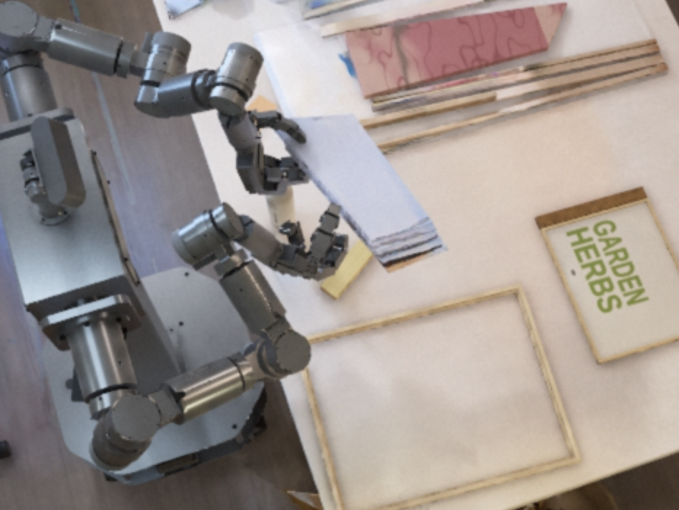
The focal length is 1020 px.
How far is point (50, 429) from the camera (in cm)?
310.2
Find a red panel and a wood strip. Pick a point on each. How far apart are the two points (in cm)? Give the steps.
Red panel: at (485, 34), depth: about 243.3 cm
Wood strip: at (557, 80), depth: about 241.3 cm
Gap in the image plane: about 20.3 cm
Depth gap = 243.3 - 241.3 = 2.0 cm
Total distance = sqrt(gap in the image plane^2 + depth gap^2) = sqrt(20.3^2 + 2.0^2) = 20.4 cm
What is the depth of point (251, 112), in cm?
193.1
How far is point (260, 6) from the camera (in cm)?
250.0
